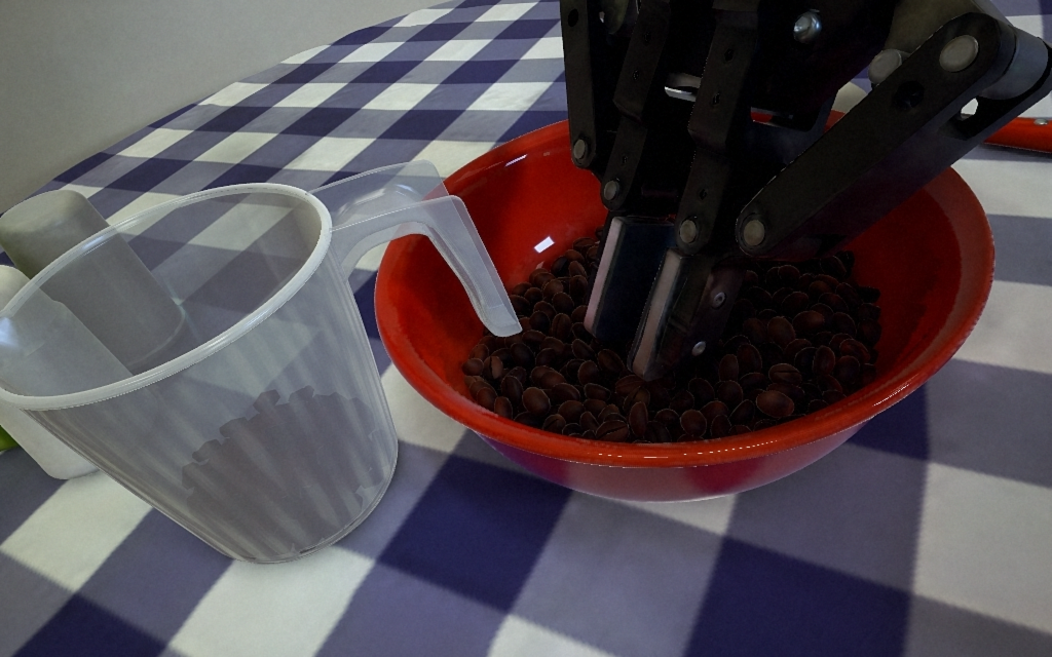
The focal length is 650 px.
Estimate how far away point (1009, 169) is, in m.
0.263
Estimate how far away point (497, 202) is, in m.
0.239
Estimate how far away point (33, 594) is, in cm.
20.0
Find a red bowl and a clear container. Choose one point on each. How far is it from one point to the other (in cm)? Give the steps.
Red bowl: pixel (935, 286), depth ≈ 16.0 cm
Clear container: pixel (242, 330), depth ≈ 13.2 cm
Gap in the image plane ≈ 15.8 cm
Depth gap = 16.0 − 13.2 = 2.8 cm
Straight-line distance = √(gap in the image plane² + depth gap²) = √(15.8² + 2.8²) = 16.0 cm
